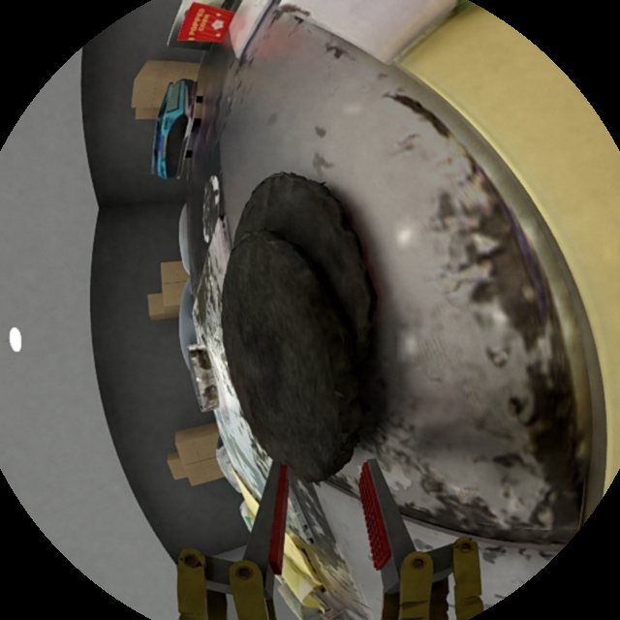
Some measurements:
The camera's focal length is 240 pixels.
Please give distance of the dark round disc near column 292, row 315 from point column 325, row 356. Around 31 millimetres
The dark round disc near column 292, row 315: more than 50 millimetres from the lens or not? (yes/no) Yes
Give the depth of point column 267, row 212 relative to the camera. Around 172 millimetres
